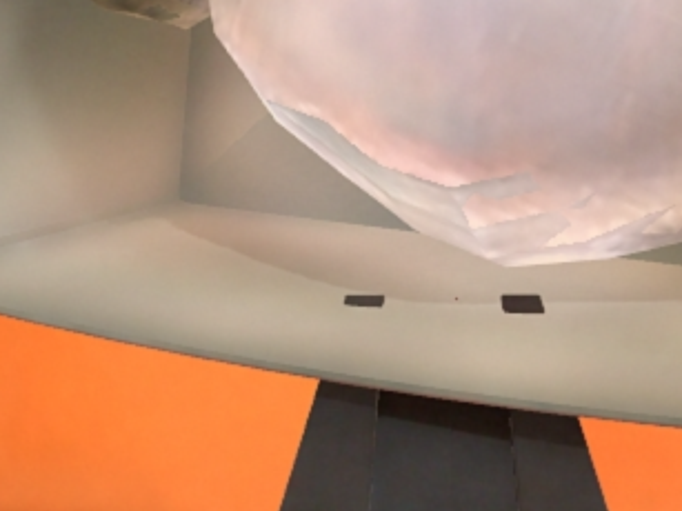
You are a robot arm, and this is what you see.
Q1. Of the point at [49, 185] and the point at [483, 358], is the latter farther from the camera? Return a boolean.
A1. False

Q2. Given the point at [332, 227] and the point at [298, 325], return the one farther from the camera.
A2. The point at [332, 227]

Q3. nearer the camera? the point at [429, 78] or the point at [18, 125]
A3. The point at [429, 78]

Q4. Where along the depth axis is the point at [52, 114], counting from the camera in centimeters?
A4. Approximately 19.9 centimetres

